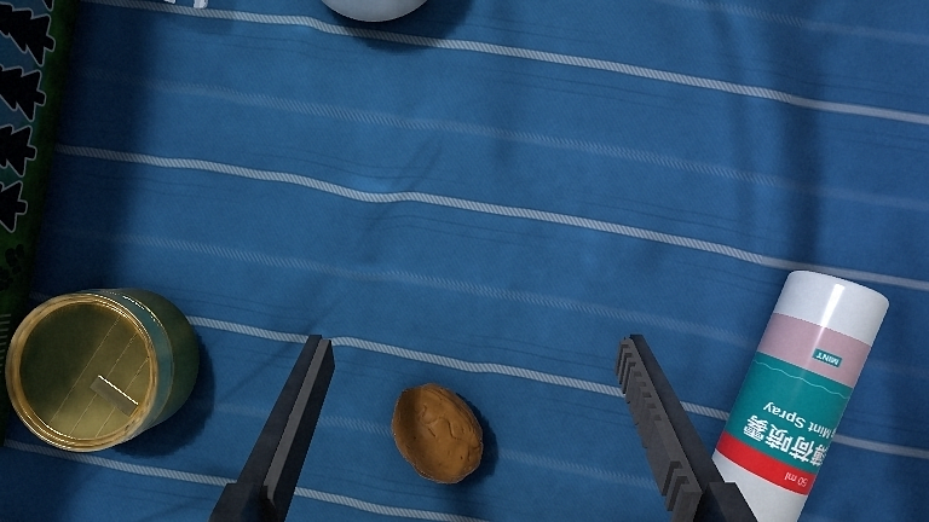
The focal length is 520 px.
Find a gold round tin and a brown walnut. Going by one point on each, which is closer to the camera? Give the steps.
Gold round tin: pixel (161, 309), depth ≈ 22.2 cm
Brown walnut: pixel (426, 409), depth ≈ 20.2 cm
Compare the depths: 20.2 < 22.2
Closer: brown walnut
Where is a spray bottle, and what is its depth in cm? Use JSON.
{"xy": [809, 357], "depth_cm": 19.1}
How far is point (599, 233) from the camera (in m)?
0.226
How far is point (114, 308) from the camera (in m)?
0.207
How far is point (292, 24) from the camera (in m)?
0.232
